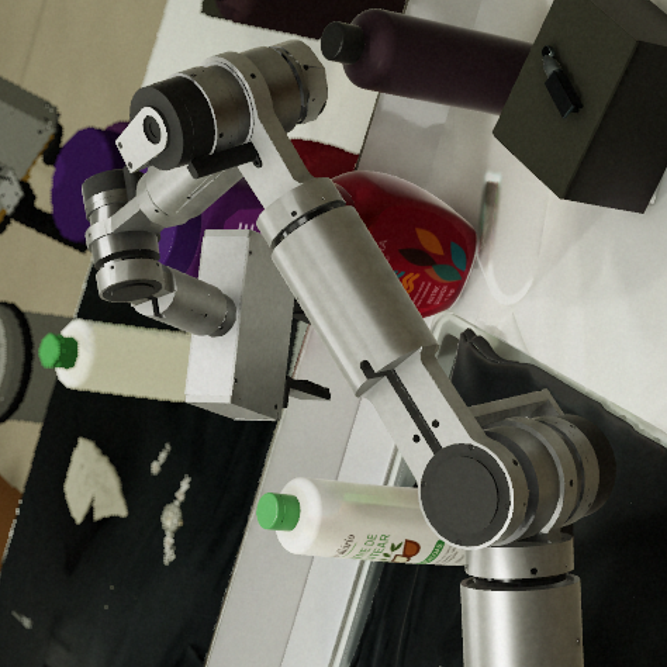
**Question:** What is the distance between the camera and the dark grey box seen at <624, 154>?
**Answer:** 2.65 metres

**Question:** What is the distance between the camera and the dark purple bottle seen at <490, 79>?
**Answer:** 2.75 metres

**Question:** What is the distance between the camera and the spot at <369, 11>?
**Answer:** 2.71 metres

